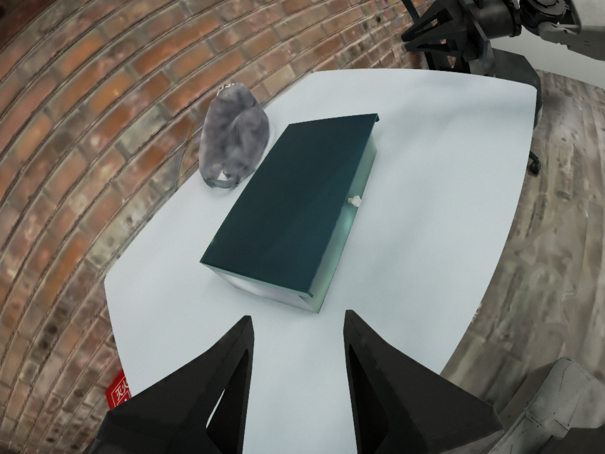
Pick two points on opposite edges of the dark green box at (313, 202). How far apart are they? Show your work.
Physical span: about 13.6 cm
Opposite edges: (250, 179), (354, 218)
Span in the image = sqrt((354 - 250)^2 + (218 - 179)^2) = 111 px
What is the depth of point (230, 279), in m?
0.278
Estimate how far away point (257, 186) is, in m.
0.309
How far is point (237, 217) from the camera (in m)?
0.289
